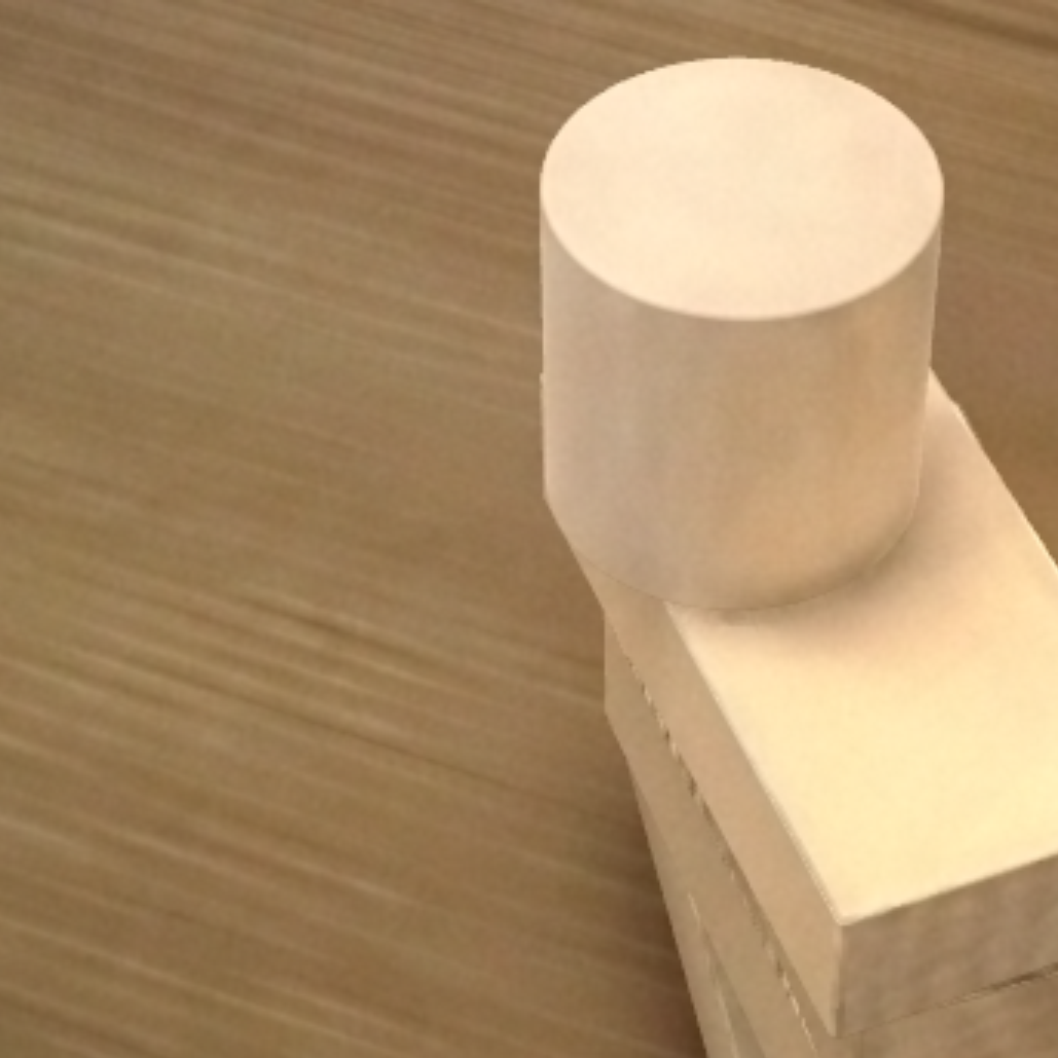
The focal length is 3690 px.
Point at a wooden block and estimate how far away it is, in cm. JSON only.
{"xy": [868, 825], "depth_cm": 26.9}
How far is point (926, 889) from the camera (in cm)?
26.5
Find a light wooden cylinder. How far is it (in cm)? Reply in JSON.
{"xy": [670, 417], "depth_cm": 26.6}
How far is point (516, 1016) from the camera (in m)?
0.327
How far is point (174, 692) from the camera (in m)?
0.348
